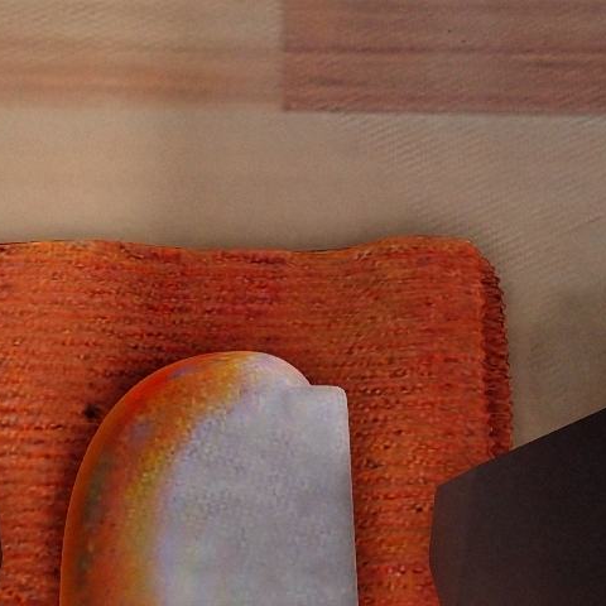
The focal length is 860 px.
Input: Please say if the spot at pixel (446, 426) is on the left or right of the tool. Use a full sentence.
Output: The lateral correction needed for the spot at pixel (446, 426) is to the right.
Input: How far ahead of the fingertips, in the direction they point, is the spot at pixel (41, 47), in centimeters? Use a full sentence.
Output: Projected onto the approach axis, the distance from the fingertips to the spot at pixel (41, 47) comes to 7.1 centimeters.
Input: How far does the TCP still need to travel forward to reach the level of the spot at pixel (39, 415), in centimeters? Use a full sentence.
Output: In the gripper's forward direction, the gap from the tips to the spot at pixel (39, 415) measures 2.4 centimeters.
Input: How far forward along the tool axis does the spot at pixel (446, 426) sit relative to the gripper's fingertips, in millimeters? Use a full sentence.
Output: Projected onto the approach axis, the distance from the fingertips to the spot at pixel (446, 426) comes to 19 millimeters.
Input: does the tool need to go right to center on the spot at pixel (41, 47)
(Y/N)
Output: N
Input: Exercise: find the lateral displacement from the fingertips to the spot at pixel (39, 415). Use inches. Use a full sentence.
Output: Seen from the wrist camera, the spot at pixel (39, 415) is offset from the fingertips by 1.1 inches to the left.
